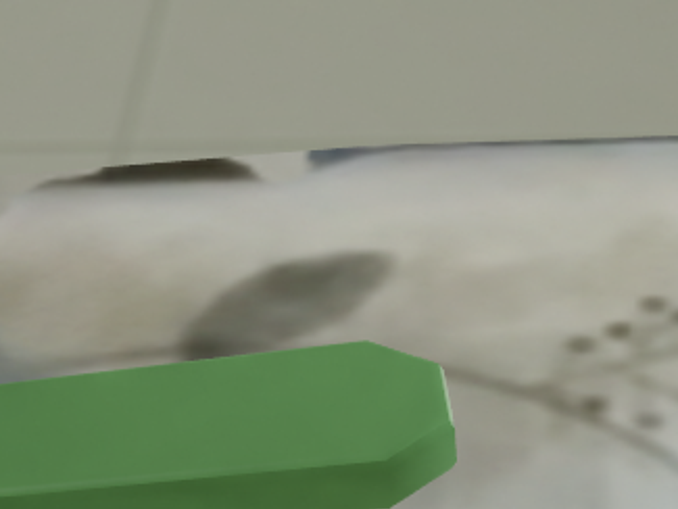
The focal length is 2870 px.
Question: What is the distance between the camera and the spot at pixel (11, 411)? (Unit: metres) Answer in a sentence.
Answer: The camera sees the spot at pixel (11, 411) at a depth of 0.241 meters.

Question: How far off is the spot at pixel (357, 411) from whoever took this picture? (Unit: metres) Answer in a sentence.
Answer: Looking through the camera, the spot at pixel (357, 411) is about 0.238 meters away.

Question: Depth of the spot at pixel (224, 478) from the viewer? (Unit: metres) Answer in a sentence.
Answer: Measured from the camera, the spot at pixel (224, 478) is 0.233 meters away.

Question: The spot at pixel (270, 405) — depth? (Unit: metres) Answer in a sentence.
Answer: The spot at pixel (270, 405) appears at a camera distance of 0.240 meters.

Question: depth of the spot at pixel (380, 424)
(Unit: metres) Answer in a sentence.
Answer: Measured from the camera, the spot at pixel (380, 424) is 0.237 meters away.

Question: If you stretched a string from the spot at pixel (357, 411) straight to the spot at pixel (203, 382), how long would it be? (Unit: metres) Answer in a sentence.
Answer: The direct distance between the spot at pixel (357, 411) and the spot at pixel (203, 382) works out to 0.014 meters.

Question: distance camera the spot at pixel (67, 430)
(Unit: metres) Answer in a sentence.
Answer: The distance between the lens and the spot at pixel (67, 430) is 0.239 meters.

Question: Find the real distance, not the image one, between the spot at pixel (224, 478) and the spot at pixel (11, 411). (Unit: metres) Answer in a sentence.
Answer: The real-world distance between the spot at pixel (224, 478) and the spot at pixel (11, 411) is approximately 0.021 meters.

